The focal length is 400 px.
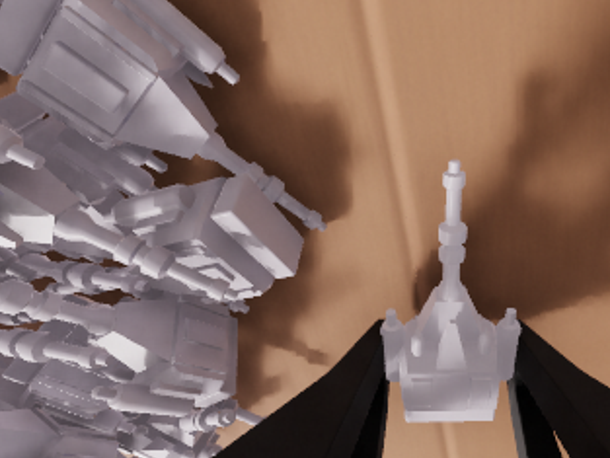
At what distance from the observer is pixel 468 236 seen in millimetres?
100

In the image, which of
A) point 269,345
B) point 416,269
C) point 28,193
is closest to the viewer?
point 28,193

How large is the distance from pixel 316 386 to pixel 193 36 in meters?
0.069

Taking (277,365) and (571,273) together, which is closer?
(571,273)

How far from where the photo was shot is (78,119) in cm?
9.3

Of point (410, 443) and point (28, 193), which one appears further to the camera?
point (410, 443)

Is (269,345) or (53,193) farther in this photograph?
(269,345)

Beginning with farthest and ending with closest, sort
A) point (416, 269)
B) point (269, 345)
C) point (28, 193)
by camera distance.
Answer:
point (269, 345) > point (416, 269) > point (28, 193)

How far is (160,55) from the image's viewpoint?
8.6 centimetres

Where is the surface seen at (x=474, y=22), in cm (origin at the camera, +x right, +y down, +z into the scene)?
(3.6, -4.2, 7.9)

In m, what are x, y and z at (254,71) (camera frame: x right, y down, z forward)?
(-0.008, -0.033, 0.098)

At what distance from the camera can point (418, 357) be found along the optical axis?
8.9cm

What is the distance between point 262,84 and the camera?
0.099 meters

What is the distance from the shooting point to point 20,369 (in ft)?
0.413

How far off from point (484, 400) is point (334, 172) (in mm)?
67

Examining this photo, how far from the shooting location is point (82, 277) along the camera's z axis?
0.370 feet

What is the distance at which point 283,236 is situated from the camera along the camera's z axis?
102mm

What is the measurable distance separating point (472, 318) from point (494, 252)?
0.076 feet

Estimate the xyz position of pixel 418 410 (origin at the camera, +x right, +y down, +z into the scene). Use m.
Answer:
(0.029, 0.046, 0.094)

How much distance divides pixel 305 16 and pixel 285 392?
0.115 m

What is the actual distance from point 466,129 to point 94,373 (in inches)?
4.39

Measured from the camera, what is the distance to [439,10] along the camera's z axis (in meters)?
0.081

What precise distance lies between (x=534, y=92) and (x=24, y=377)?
0.142m
